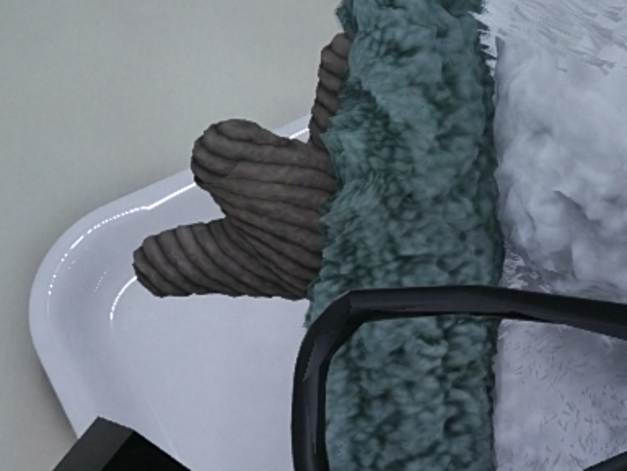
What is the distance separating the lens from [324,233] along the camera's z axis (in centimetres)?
31.4

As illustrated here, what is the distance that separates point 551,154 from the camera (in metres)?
0.296

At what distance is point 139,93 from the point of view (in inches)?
19.59

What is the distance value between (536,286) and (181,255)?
0.228ft

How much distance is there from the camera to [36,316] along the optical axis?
0.448m

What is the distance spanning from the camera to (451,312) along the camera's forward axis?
0.195 m

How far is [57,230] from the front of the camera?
0.477 metres

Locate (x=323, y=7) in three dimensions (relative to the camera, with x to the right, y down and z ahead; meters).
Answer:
(0.003, -0.065, 0.509)

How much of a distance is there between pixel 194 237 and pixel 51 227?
0.507 feet

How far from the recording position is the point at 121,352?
0.453m

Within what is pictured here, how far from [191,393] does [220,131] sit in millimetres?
142

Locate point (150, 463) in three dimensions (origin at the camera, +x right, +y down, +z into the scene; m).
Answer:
(-0.021, 0.029, 0.229)

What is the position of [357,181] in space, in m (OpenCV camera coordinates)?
(0.008, -0.009, 0.309)

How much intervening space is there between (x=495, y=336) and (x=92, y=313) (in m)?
0.164

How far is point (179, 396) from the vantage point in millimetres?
445

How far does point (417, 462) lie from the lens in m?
0.310

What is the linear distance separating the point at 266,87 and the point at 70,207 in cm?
6.4

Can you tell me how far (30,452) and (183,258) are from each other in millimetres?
135

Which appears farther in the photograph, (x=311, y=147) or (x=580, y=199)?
(x=311, y=147)
